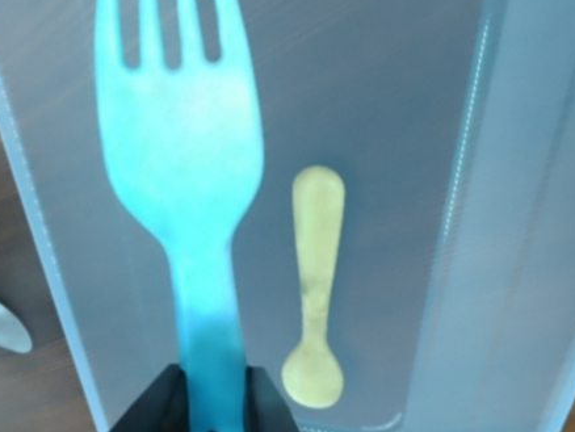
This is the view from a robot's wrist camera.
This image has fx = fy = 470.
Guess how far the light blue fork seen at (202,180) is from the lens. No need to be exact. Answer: Maybe 3 inches.
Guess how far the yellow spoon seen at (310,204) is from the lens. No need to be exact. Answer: Maybe 8 inches.
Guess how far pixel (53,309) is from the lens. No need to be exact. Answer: Maybe 12 inches.
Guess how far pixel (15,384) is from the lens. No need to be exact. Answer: Maybe 14 inches.
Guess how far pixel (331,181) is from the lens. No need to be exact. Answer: Maybe 8 inches.
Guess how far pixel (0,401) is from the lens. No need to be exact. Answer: Maybe 14 inches.
